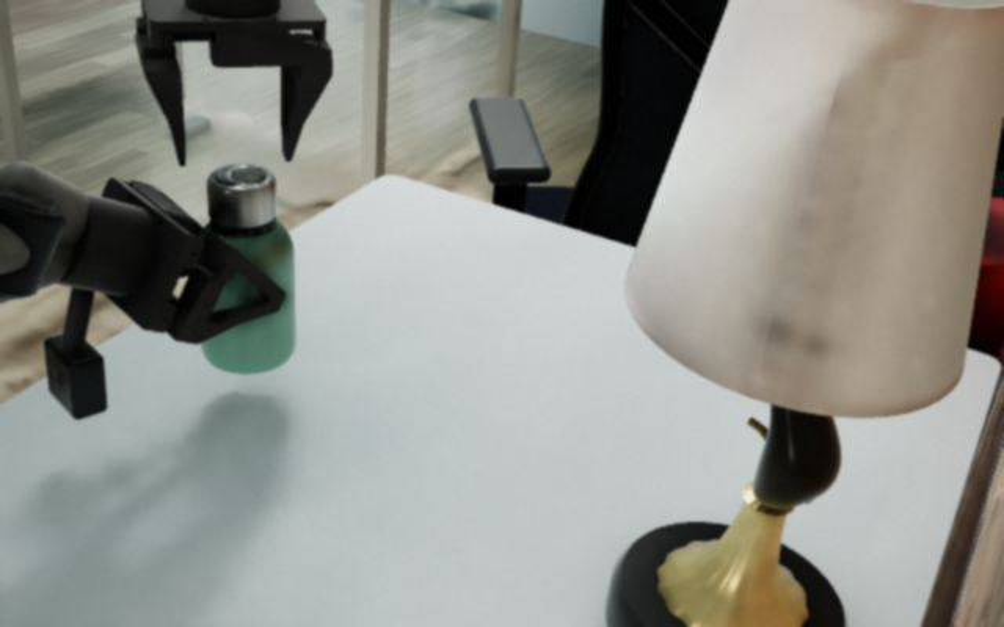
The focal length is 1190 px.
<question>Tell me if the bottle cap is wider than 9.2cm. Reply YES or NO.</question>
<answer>NO.</answer>
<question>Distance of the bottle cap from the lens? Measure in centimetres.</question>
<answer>The bottle cap has a depth from the camera of 76.1cm.</answer>
